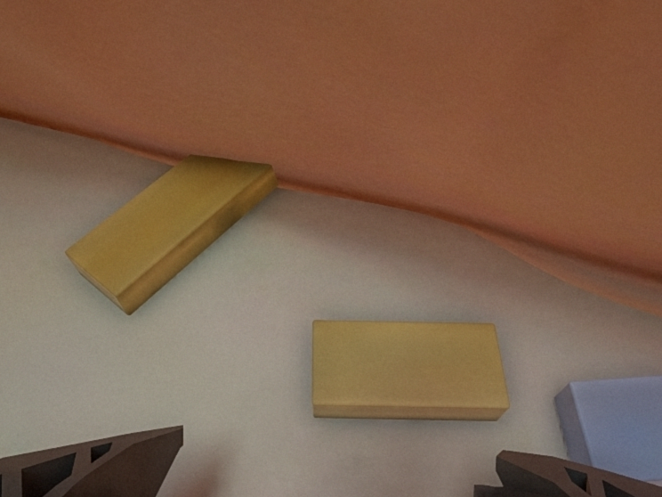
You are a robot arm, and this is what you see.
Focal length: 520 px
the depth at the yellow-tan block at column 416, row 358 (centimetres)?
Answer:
15.9
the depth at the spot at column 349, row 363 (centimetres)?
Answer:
15.8
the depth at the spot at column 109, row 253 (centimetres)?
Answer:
17.9
